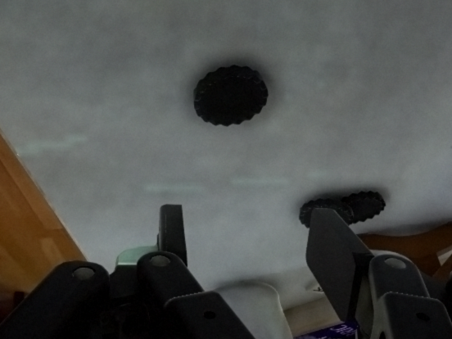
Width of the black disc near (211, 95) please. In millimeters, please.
32 millimeters

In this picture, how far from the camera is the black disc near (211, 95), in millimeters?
203 millimeters

